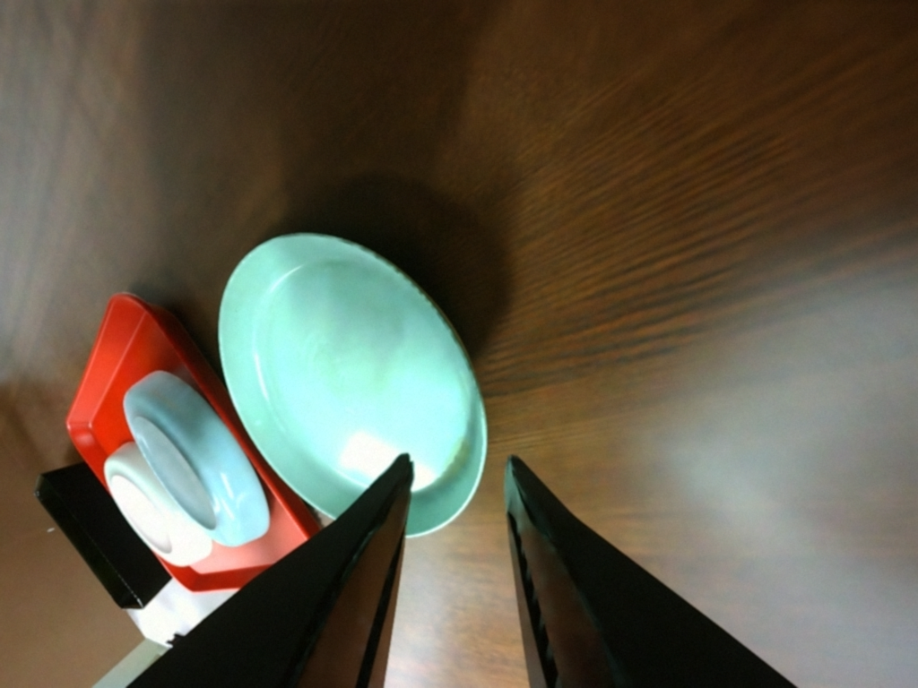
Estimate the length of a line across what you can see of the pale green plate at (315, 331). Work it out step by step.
Real span ≈ 18.4 cm
Edge pixels: (252, 250), (454, 518)
Apparent span = √((454 − 252)² + (518 − 250)²) = 336 px
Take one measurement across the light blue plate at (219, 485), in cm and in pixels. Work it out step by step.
Real span ≈ 16.4 cm
Edge pixels: (141, 380), (253, 539)
Apparent span = √((253 − 141)² + (539 − 380)²) = 194 px
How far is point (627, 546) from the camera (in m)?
0.138
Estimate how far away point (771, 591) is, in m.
0.119
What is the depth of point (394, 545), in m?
0.066
